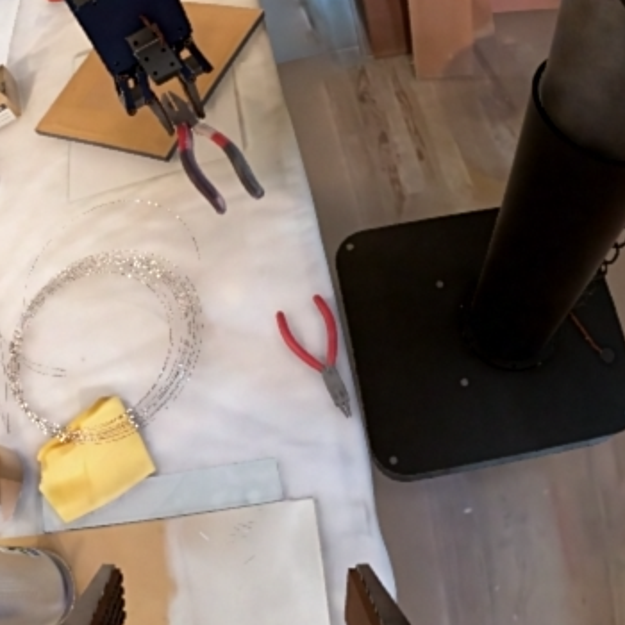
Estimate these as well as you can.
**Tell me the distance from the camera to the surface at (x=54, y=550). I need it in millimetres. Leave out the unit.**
508

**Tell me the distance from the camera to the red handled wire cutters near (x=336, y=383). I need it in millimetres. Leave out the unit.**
543

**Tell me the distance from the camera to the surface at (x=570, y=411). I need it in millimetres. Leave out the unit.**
1018

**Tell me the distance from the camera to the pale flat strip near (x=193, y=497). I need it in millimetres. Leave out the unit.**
520

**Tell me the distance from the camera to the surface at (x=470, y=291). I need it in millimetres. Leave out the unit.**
1113

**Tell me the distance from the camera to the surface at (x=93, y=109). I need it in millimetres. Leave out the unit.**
714

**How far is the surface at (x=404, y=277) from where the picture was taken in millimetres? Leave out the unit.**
1151

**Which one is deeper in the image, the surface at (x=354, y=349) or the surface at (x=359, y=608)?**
surface at (x=354, y=349)

